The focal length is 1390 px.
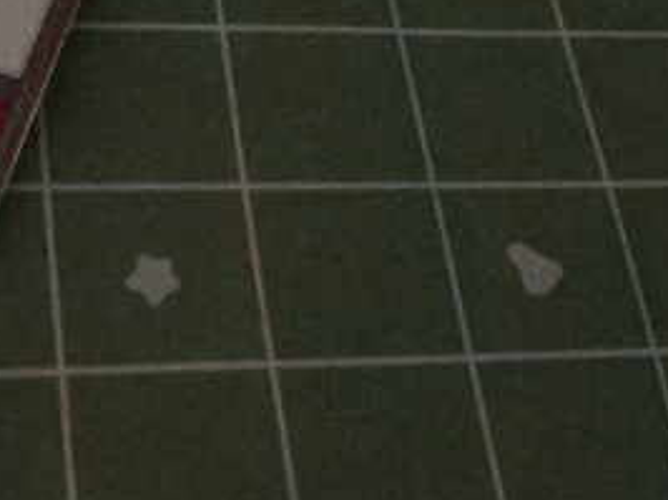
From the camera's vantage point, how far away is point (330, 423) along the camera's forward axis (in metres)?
0.33

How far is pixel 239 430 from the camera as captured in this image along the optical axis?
0.32 metres

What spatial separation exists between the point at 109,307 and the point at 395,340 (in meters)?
0.07

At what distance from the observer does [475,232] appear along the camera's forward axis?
36.2 cm

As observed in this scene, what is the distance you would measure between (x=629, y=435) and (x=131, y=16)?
16.6 centimetres

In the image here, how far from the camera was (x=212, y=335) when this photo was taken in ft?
1.07

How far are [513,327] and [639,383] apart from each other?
34 millimetres

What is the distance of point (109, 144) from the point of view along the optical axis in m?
0.34

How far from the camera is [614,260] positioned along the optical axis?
1.214 feet

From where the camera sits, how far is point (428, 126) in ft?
1.23

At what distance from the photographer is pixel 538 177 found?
0.38 metres

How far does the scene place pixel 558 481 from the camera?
33.5 cm

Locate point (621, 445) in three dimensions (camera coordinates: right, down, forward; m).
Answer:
(0.069, 0.048, 0.344)

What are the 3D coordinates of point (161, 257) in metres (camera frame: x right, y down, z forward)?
(-0.042, 0.002, 0.334)

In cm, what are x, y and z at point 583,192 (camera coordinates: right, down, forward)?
(6.6, -1.5, 37.8)
